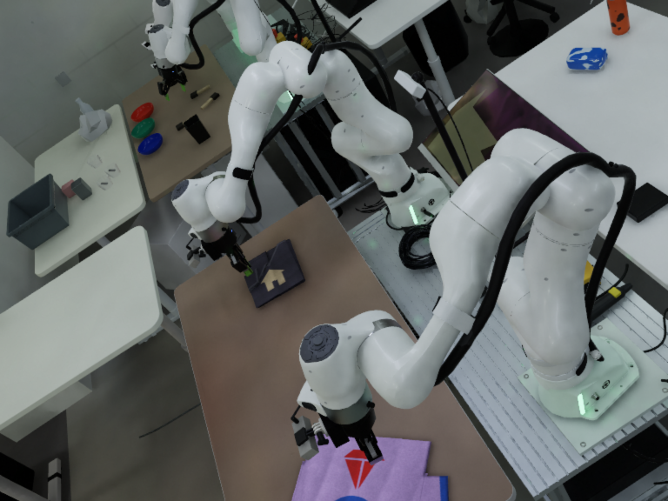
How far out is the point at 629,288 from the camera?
1606 mm

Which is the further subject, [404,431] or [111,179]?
[111,179]

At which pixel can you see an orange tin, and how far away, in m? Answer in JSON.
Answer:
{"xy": [617, 8], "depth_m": 2.114}

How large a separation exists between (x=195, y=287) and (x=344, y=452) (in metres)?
0.90

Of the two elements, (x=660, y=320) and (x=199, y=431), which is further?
(x=199, y=431)

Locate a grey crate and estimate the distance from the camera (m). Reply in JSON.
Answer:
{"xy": [51, 205], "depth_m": 2.990}

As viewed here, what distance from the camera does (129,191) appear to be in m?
3.05

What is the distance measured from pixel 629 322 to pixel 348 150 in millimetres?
890

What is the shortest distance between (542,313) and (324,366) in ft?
1.45

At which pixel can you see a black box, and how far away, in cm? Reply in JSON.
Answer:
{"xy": [192, 124], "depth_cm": 296.5}

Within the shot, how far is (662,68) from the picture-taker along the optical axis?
6.572 ft

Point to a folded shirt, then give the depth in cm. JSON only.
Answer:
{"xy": [264, 287], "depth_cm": 198.7}

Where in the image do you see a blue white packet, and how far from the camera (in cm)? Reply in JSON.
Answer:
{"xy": [582, 57], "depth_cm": 212.0}

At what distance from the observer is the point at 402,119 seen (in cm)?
182.4

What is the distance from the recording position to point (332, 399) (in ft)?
3.47

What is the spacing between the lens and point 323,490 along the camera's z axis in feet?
4.80

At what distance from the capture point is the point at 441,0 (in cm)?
288.6

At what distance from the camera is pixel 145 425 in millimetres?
3095

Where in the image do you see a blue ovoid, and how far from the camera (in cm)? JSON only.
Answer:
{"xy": [155, 138], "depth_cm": 326.5}

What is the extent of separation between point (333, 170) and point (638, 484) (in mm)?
2012

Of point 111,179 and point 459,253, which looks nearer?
point 459,253

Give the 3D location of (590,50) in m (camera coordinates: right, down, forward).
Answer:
(0.838, -0.656, 2.118)

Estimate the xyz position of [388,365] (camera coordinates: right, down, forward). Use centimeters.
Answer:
(8.3, 17.6, 98.8)
